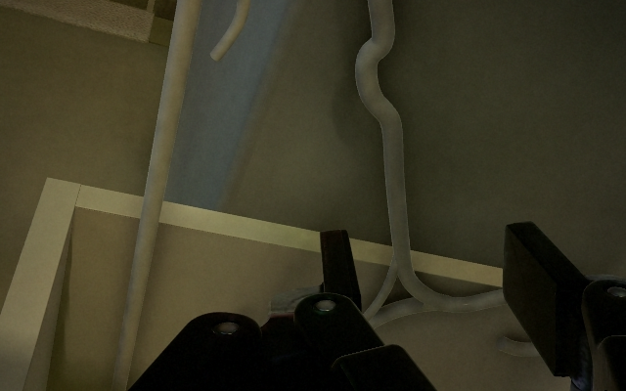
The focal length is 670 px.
Input: Must the end effector translate rightward to align with the point at (584, 163)?
Output: Yep
Input: You're looking through the wrist camera. How would you move to aim straight at the point at (492, 334)?
Output: Right by 69 mm and down by 112 mm
Input: Tell me which way, left or right, the TCP should go for the point at (457, 199).
Output: Right
Input: Tell the distance of the fingers tips to the white coat hanger at (420, 301).
Output: About 145 mm
Input: Advance the TCP 200 mm along its approach direction: would it remain short of the point at (492, 334)?
Output: Nope
Input: Does the TCP fall short of the point at (584, 163) after 60 mm along its heading?
Output: Yep
